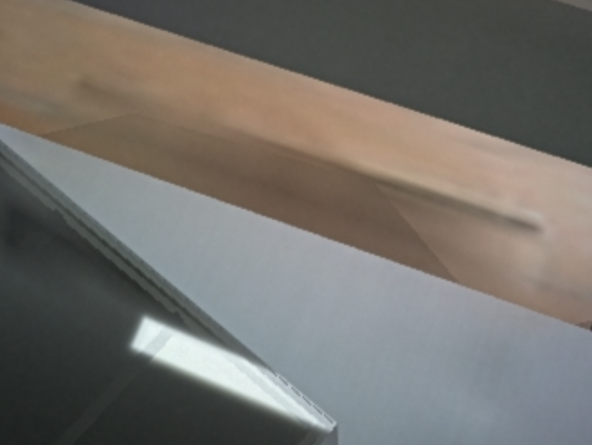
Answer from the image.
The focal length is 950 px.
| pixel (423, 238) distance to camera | 0.504 m. |
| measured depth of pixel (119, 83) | 0.551 m. |
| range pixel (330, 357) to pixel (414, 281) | 0.057 m. |
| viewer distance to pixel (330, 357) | 0.463 m. |
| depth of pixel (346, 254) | 0.483 m. |
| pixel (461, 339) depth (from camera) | 0.463 m. |
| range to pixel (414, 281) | 0.475 m. |
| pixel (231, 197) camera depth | 0.519 m. |
